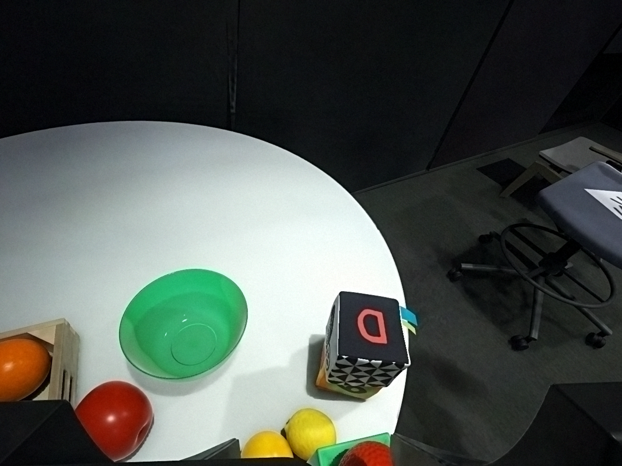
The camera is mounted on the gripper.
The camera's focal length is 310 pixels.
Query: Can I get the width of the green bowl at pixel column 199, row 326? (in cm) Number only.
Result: 14.9
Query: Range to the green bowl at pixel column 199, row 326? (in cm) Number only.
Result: 47.0
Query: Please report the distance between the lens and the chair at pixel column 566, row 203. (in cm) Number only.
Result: 120.7
